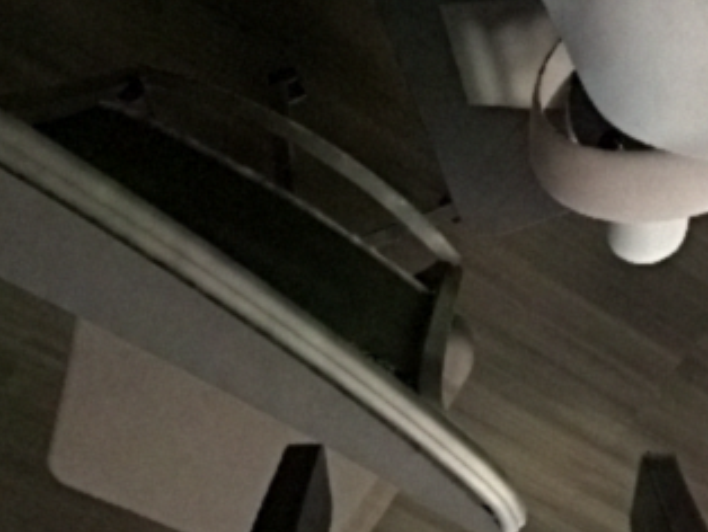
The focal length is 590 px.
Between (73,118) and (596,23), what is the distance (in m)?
0.645

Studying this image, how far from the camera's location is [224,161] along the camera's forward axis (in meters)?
0.688

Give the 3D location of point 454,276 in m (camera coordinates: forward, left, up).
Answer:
(0.707, -0.138, -0.015)

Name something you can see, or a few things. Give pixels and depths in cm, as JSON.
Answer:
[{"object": "grey office chair", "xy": [152, 224], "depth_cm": 15.5}]

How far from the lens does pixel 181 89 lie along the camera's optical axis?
73.6cm

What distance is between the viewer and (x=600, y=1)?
0.093 metres

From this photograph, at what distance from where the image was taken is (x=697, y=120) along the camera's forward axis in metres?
0.110

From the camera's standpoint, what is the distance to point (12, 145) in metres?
0.156

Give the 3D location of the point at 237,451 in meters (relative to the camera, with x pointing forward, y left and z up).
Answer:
(0.759, 0.120, -0.232)

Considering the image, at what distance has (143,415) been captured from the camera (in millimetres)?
771

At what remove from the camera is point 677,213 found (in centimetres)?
15.7

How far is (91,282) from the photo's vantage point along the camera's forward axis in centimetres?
19.8
